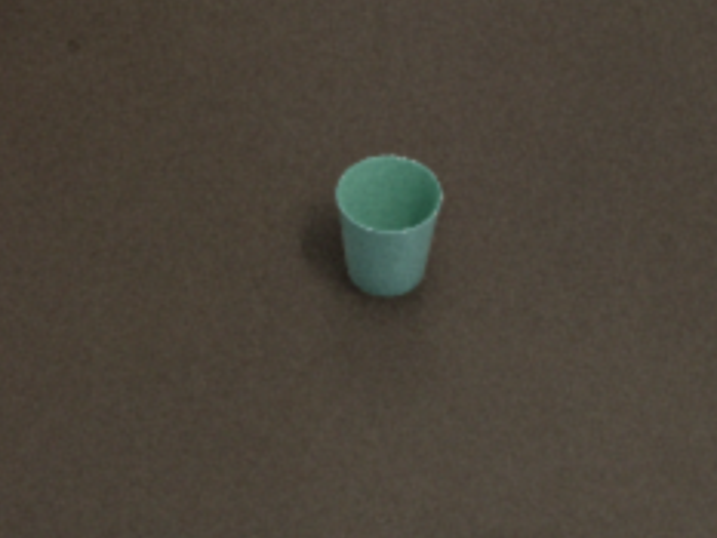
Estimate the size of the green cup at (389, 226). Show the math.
True span ≈ 10.5 cm
Edges: (389, 156), (389, 297)
Span in the image = 297 - 156 = 141 px
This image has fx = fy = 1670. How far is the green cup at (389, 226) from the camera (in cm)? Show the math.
Distance = focal length · true span / span in the image = 1670 · 10.5 / 141 = 124.4 cm
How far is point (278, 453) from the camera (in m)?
1.15
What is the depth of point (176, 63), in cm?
140.2
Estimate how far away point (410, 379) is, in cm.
120.4
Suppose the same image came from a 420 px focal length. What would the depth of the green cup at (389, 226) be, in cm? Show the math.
Distance = focal length · true span / span in the image = 420 · 10.5 / 141 = 31.3 cm
